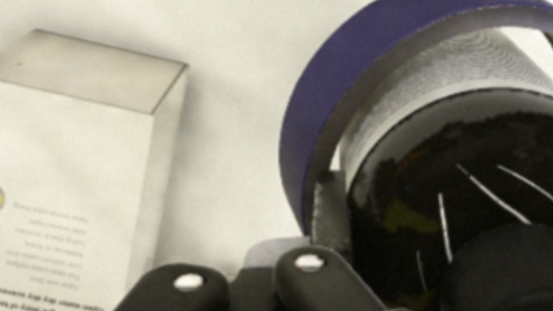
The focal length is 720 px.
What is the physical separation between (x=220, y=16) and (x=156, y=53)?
2.8 centimetres

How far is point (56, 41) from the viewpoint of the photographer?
259 mm

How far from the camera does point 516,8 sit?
0.147m

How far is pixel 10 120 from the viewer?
21.9cm

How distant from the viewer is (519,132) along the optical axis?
121 millimetres

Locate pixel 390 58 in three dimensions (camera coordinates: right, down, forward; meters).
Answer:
(0.024, -0.020, 0.146)

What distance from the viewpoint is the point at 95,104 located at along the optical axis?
215 millimetres

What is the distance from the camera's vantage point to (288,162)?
0.549 ft

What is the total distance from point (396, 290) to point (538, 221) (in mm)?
28

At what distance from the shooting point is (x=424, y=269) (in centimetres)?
12.3

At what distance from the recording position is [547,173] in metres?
0.118

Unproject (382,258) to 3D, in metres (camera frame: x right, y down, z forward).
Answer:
(0.019, 0.018, 0.128)

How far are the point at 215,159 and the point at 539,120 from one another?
176 mm

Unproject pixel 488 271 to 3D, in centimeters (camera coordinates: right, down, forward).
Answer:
(3.2, 1.8, 10.8)

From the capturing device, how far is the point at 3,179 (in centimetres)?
22.6

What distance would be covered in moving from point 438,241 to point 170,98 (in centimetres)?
13.8

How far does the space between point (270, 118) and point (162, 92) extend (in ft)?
0.178
